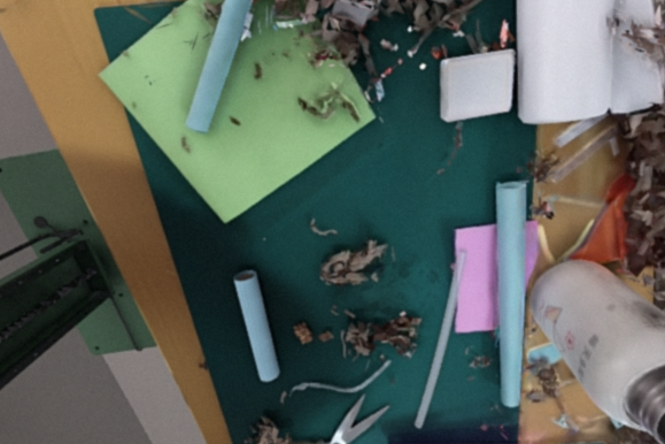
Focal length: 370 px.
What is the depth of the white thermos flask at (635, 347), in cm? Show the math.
Actual size ≈ 7.4 cm
Edges: (594, 403), (663, 311)
Size in pixels = sqrt((663 - 594)^2 + (403 - 311)^2) = 115 px
Distance = focal length * actual size / size in pixels = 370 * 7.4 / 115 = 23.8 cm
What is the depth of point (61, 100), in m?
0.267
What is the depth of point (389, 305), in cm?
32.9
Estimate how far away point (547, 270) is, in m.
0.320
